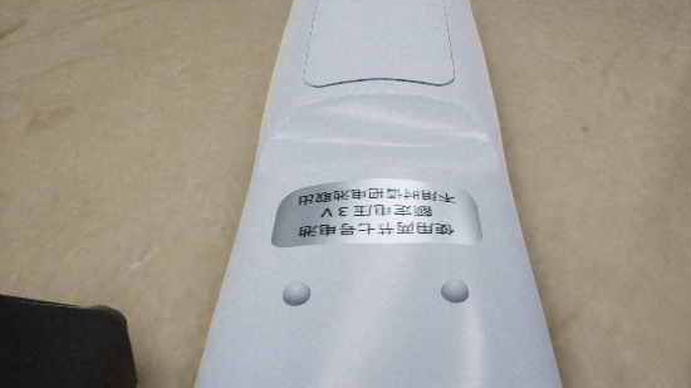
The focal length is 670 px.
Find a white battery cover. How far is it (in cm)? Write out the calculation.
Location: (388, 15)
Edges: (315, 13), (444, 12)
Size in pixels = sqrt((444 - 315)^2 + (13 - 12)^2) = 129 px
Physical size: about 2.7 cm
Depth = focal length * physical size / size in pixels = 670 * 2.7 / 129 = 14.0 cm
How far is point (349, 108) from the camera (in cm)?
11.1
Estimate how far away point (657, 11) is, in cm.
18.6
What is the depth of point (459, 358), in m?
0.072
